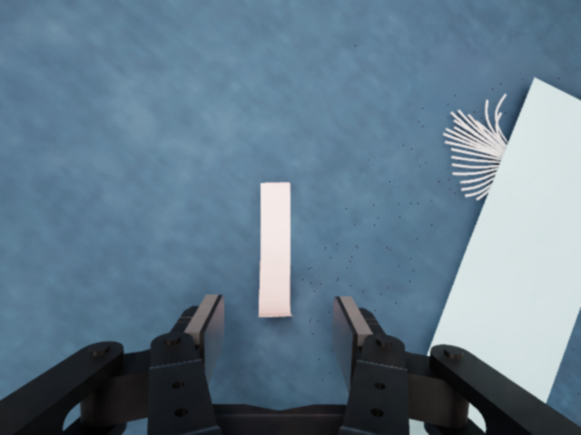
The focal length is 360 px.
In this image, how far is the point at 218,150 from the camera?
0.184 metres

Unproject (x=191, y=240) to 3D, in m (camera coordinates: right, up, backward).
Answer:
(-0.050, -0.012, -0.180)

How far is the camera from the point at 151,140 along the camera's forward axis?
18.2cm

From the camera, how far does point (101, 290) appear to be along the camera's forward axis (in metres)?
0.176

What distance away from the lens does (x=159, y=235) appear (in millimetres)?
179

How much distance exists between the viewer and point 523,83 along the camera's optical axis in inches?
7.65

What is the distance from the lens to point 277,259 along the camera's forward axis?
0.180 m

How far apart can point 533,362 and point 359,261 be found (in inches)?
4.04

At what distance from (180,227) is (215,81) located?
0.258 ft

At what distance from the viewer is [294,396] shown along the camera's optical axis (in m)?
0.177

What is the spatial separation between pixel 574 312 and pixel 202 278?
0.633 ft

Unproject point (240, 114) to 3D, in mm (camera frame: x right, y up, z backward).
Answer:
(-26, 54, -186)

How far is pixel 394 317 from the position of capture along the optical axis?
0.597 ft

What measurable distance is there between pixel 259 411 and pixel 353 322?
53 millimetres
